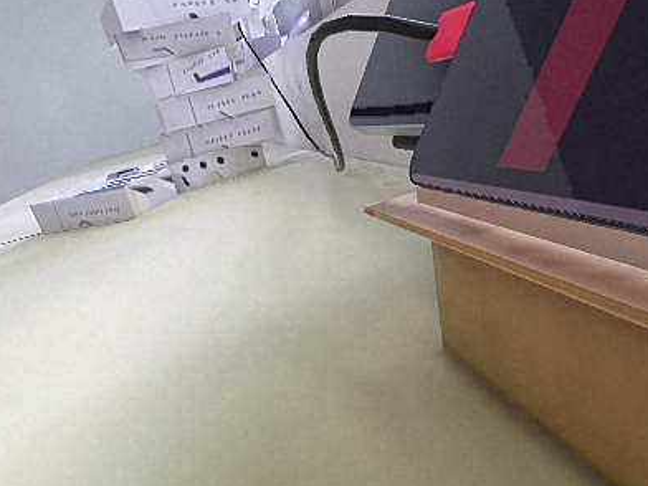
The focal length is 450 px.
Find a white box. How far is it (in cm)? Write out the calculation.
Pixel: (106, 200)
Edge pixels: (34, 216), (175, 188)
Size in the image = sqrt((175 - 34)^2 + (216 - 188)^2) = 144 px
Real size ≈ 16.0 cm
Depth = focal length * real size / size in the image = 450 * 16.0 / 144 = 50.0 cm
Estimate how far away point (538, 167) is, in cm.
7.2
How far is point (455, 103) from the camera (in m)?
0.098
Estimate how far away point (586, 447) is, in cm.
8.8
